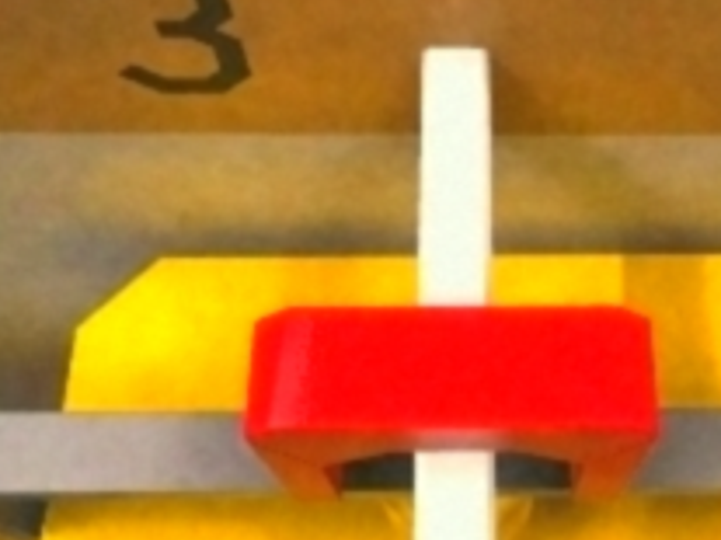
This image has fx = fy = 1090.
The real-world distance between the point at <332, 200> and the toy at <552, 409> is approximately 8 centimetres.
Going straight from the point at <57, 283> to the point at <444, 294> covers 11 centimetres.
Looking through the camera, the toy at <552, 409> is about 10 centimetres away.
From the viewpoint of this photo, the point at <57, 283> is 21 centimetres away.
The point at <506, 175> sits 16 centimetres from the camera.
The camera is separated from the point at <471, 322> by 11 centimetres.
